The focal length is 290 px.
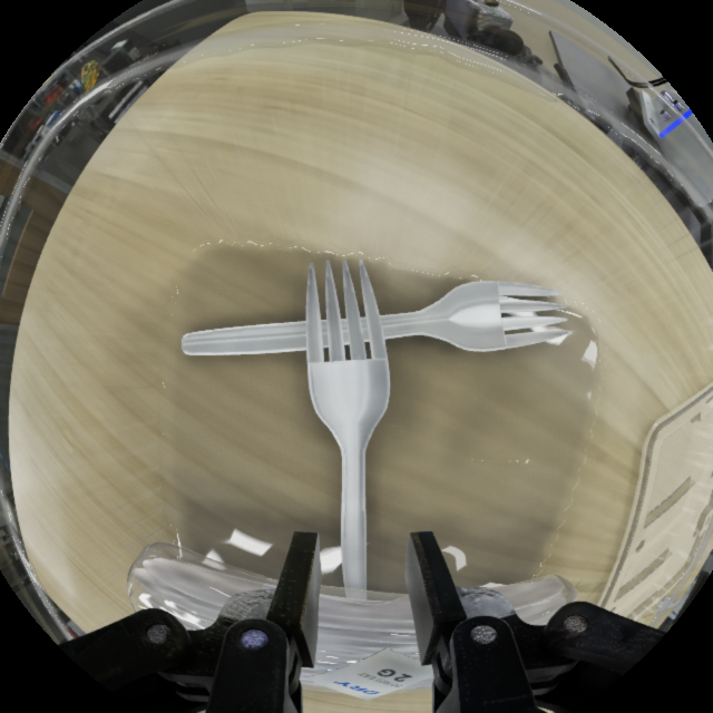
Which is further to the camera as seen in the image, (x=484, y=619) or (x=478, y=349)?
(x=478, y=349)

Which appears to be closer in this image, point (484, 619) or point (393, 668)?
point (484, 619)

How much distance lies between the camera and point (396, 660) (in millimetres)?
62

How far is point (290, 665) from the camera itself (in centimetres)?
3.1

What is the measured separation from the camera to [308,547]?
66mm

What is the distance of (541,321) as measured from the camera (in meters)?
0.10

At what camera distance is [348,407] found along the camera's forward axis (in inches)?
3.82

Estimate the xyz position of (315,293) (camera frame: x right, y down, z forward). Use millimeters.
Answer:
(-14, -21, 95)

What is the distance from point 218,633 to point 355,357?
8.9cm

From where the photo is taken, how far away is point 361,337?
97mm

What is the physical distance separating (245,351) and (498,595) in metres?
0.11

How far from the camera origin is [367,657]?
62mm

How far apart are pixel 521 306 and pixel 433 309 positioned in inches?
1.53

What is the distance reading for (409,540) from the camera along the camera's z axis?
0.07 metres

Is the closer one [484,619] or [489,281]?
[484,619]

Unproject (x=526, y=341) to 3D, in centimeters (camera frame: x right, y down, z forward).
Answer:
(6.7, -0.6, 9.9)
